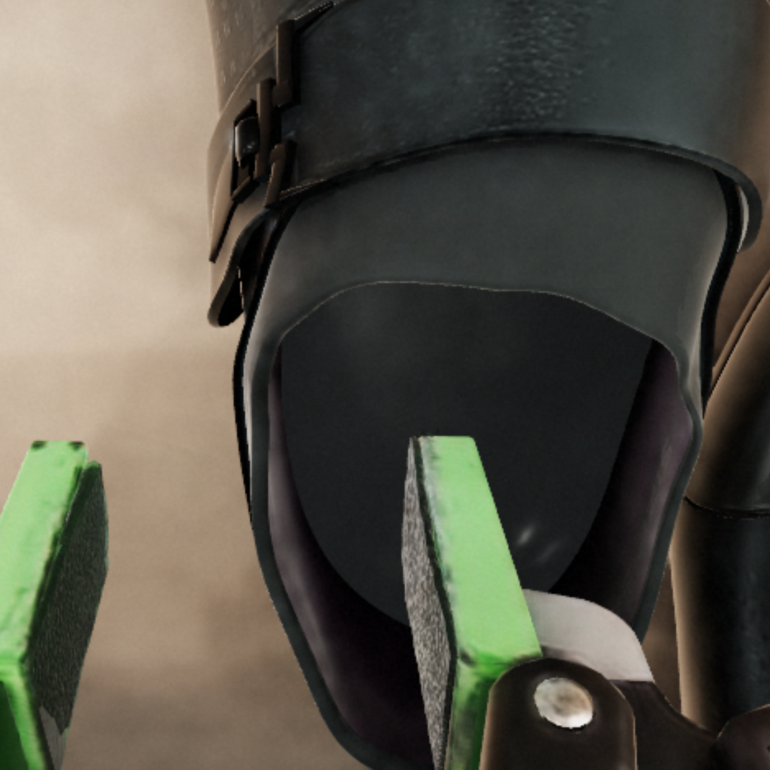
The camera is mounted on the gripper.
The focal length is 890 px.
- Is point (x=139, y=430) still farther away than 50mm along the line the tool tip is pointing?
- yes
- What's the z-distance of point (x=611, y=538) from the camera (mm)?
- about 173mm
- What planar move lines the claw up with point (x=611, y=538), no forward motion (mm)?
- 68mm to the right, 39mm down
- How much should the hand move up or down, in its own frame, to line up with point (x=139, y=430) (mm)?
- 61mm down
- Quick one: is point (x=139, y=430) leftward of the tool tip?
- yes
